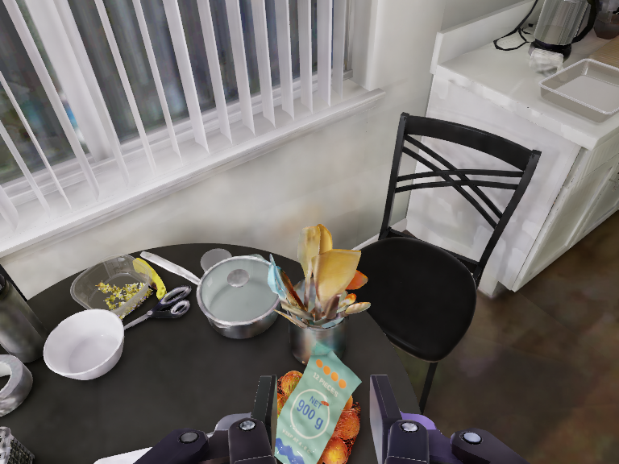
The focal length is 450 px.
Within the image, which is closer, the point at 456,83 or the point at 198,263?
the point at 198,263

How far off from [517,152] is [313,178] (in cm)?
68.8

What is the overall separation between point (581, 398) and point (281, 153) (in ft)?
4.705

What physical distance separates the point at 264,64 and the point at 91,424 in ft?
3.309

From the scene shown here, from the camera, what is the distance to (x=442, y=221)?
6.839ft

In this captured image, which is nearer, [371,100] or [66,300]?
[66,300]

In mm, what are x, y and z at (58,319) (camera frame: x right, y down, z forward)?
(-612, 213, 1105)

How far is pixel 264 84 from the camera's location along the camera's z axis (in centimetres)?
136.6

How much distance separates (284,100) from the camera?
145.5 centimetres

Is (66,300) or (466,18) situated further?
(466,18)

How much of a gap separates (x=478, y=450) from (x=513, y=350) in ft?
6.316

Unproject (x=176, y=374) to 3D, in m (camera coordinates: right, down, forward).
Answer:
(-0.293, 0.314, 1.000)

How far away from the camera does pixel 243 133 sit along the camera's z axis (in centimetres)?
141.5

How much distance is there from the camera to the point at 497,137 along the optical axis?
1402mm

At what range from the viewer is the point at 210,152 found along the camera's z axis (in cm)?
134.4

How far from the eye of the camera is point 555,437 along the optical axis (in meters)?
1.602

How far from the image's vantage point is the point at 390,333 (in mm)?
1385
